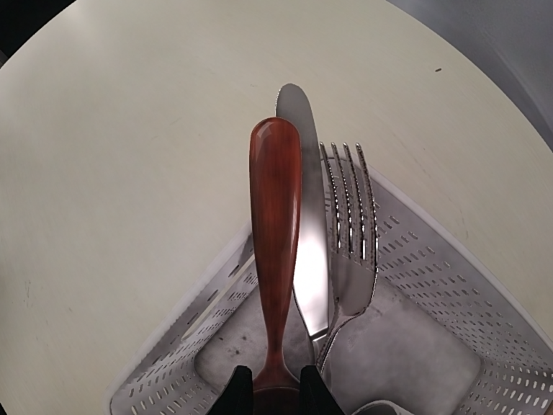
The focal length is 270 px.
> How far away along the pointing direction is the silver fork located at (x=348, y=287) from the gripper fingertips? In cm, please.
2.0 centimetres
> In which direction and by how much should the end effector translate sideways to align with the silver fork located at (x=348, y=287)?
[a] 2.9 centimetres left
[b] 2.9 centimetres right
b
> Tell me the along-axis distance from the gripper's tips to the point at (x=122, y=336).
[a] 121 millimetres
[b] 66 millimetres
b
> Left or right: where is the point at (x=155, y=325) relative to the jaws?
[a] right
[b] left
b
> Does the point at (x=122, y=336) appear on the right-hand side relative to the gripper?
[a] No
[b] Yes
a
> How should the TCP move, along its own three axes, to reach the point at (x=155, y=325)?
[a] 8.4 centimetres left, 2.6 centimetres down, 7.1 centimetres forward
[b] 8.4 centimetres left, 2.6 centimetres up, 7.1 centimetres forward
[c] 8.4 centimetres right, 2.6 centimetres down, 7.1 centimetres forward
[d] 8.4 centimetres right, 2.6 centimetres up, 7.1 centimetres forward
a
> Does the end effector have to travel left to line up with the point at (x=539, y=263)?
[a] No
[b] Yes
a
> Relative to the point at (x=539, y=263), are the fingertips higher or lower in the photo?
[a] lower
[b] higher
a
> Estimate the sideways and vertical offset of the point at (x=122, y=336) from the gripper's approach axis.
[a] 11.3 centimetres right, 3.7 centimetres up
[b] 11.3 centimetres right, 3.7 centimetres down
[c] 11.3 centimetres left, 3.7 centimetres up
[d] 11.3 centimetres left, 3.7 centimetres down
d
